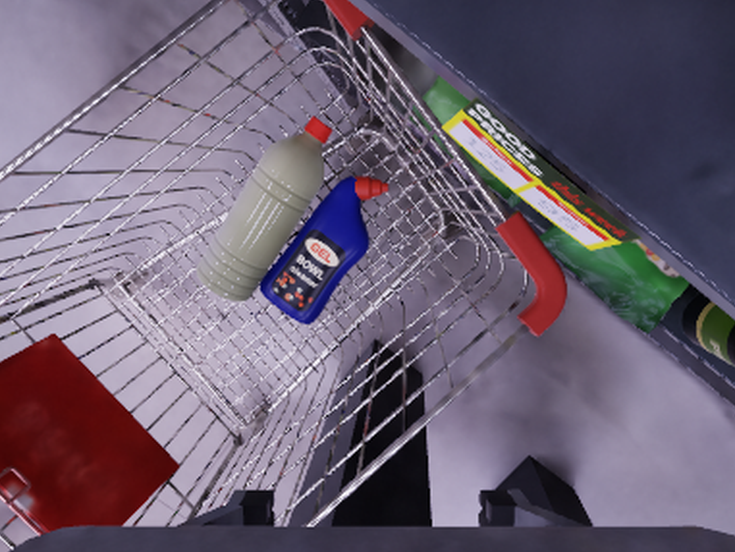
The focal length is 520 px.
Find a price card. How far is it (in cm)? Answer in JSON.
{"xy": [502, 147], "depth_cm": 26.0}
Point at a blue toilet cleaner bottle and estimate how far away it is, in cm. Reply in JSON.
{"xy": [330, 255], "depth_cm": 65.7}
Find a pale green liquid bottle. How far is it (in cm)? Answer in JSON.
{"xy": [299, 165], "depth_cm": 60.2}
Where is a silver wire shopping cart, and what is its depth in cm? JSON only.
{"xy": [54, 415], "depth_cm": 61.6}
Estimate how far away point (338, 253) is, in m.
0.656
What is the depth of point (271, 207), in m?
0.615
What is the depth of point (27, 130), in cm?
113.6
